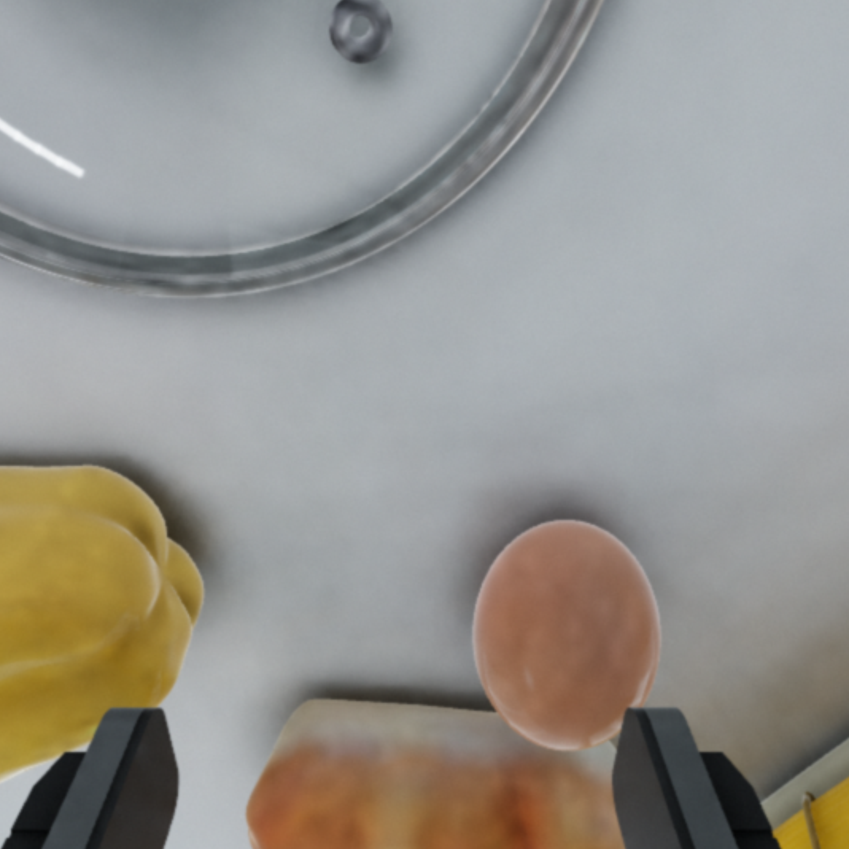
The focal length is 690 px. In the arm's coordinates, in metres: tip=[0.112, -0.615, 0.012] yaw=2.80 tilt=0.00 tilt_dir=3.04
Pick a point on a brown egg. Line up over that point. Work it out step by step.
Brown egg: pixel (531, 633)
Spot straight below the gripper: (401, 457)
Error right in the image ≈ 0.029 m
Error up in the image ≈ -0.021 m
Image right, in the arm's axes = (cos(yaw), sin(yaw)) = (cos(2.80), sin(2.80)) = (-0.942, 0.335)
Image up, in the arm's axes = (-sin(yaw), cos(yaw)) = (-0.335, -0.942)
Move = error right × image right + error up × image up = 0.029 × (-0.942, 0.335) + (-0.021) × (-0.335, -0.942) = (-0.020, 0.029) m
New position = tip + move = (0.112, -0.615) + (-0.020, 0.029) = (0.092, -0.586) m
Distance to move = √((-0.020)² + 0.029²) = 0.035 m
Already lined up (within 0.02 m)? 0.035 ≥ 0.02, so no
